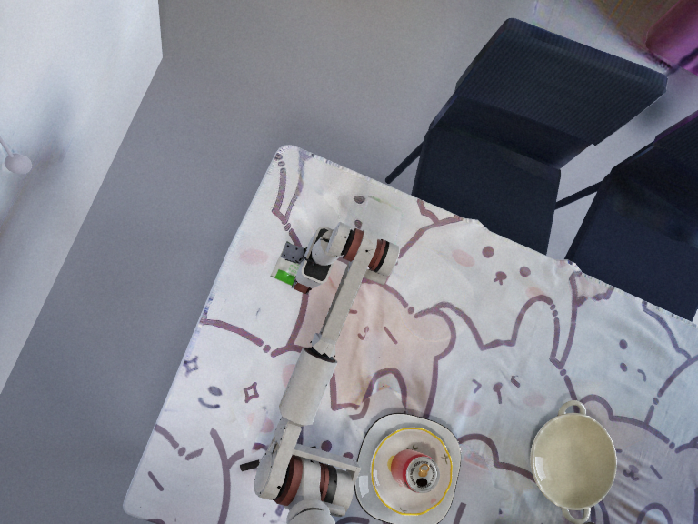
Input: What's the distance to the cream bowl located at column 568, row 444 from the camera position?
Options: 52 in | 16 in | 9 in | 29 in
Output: 52 in
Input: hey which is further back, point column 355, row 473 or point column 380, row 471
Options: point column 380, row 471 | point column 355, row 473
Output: point column 380, row 471
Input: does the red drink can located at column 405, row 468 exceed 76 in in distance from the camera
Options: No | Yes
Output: No
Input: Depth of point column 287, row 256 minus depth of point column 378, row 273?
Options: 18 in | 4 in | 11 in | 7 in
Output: 7 in
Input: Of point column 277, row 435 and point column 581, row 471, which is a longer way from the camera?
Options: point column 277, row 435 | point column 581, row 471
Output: point column 581, row 471
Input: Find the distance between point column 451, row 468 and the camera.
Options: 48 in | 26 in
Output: 48 in
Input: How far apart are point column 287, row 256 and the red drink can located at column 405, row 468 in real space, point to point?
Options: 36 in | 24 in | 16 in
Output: 16 in
